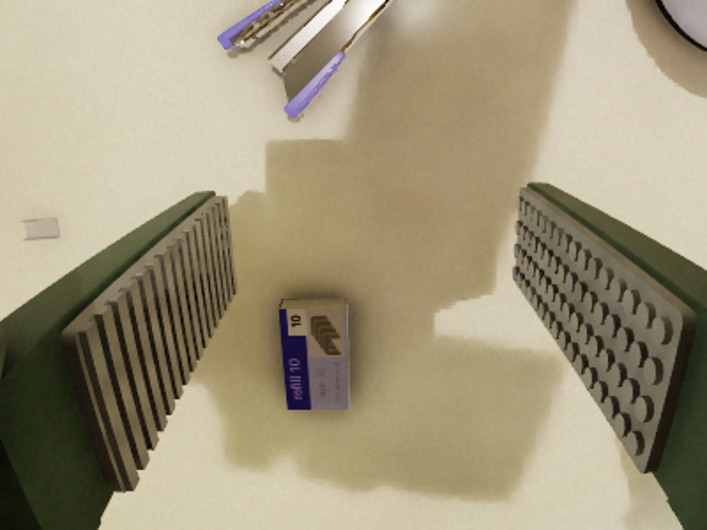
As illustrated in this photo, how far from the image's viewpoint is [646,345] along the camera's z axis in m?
0.058

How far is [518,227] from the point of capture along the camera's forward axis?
0.367ft

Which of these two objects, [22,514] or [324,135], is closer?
[22,514]

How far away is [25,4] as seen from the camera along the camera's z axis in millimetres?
197

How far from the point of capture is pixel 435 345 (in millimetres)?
247

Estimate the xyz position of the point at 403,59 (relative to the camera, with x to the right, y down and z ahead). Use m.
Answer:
(0.019, -0.081, 0.207)

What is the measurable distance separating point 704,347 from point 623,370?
0.016 metres

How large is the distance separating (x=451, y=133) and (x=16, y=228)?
7.98 inches

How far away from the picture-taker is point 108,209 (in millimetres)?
228

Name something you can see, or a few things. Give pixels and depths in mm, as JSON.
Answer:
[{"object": "purple-tipped stapler", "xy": [333, 41], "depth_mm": 189}]

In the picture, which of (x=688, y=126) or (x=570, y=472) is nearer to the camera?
(x=688, y=126)

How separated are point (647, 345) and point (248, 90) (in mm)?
189

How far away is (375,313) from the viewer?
0.242 meters

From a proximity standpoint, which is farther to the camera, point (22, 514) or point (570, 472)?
point (570, 472)

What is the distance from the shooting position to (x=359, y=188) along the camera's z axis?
22.4cm

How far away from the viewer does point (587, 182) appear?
0.221m

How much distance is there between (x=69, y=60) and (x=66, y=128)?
29 mm

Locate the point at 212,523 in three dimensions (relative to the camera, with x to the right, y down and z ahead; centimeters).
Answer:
(-8.2, 14.7, 28.7)
